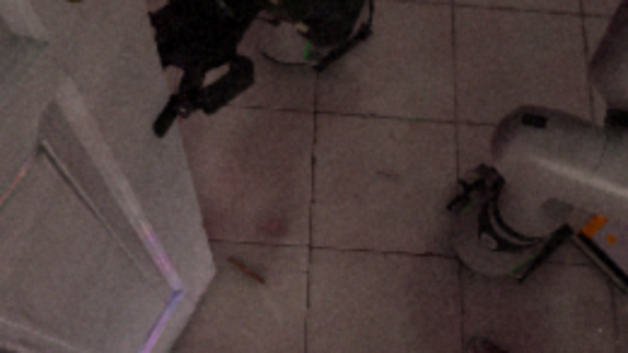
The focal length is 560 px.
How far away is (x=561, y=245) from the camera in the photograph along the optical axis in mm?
1168

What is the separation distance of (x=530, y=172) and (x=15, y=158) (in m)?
0.646

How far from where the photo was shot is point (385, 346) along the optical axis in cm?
104.3

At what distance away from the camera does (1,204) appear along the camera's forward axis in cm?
35.5

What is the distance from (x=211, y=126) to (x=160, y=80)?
724 millimetres

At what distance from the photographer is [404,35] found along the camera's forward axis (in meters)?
1.344

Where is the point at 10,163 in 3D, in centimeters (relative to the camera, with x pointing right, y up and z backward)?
(-19.4, 0.7, -35.4)

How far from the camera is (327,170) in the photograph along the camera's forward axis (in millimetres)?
1185

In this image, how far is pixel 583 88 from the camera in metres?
1.331

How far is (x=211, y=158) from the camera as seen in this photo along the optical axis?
117.1 cm

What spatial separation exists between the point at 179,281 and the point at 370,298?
0.406 metres

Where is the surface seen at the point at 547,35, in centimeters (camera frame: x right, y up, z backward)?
(52.1, 30.4, -138.1)

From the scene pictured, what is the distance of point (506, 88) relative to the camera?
51.63 inches

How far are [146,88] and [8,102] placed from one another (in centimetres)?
15.7

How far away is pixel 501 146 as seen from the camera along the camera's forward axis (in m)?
0.799

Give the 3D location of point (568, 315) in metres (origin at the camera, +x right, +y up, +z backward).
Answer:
(0.495, -0.279, -1.107)
